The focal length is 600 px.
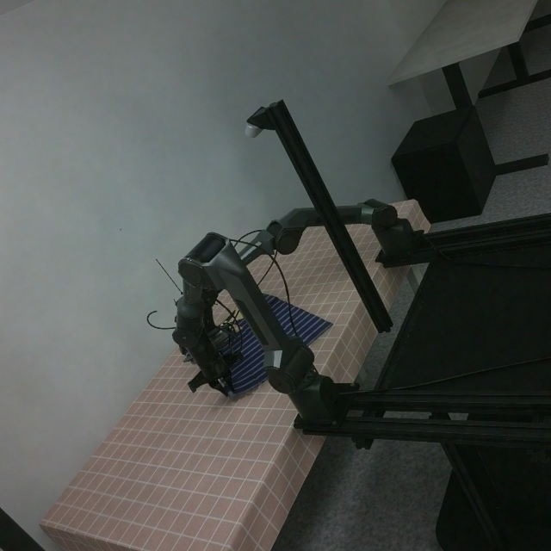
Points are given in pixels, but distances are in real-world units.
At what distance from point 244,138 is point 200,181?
320 millimetres

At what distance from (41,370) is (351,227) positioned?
3.344ft

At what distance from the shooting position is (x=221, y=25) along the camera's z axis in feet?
7.281

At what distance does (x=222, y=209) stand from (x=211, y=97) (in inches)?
15.73

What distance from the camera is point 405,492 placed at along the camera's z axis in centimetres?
195.2

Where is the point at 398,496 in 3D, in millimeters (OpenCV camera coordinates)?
(397, 715, 1954)

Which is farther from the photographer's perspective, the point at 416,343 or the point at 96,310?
the point at 96,310

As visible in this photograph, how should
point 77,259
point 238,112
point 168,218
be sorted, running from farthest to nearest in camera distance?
point 238,112 > point 168,218 > point 77,259

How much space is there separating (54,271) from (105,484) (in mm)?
546

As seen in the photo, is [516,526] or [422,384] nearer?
[422,384]

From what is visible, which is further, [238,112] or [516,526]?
[238,112]

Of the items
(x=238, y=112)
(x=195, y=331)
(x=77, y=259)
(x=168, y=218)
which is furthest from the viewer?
(x=238, y=112)

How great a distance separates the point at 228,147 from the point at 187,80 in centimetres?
27.0

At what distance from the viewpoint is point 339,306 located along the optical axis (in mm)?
1596

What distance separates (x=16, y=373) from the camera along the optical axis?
144.4 cm

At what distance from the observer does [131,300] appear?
173.9 centimetres

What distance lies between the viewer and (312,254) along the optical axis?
1.927 meters

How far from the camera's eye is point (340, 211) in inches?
61.55

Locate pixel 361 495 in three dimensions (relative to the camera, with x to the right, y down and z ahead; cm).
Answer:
(28.8, 73.8, 202.6)

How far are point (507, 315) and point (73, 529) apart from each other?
42.10 inches

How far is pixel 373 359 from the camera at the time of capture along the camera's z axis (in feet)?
8.471

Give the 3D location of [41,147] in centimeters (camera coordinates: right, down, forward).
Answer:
(-60.8, -33.3, 157.1)

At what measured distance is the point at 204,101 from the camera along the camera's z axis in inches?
82.42
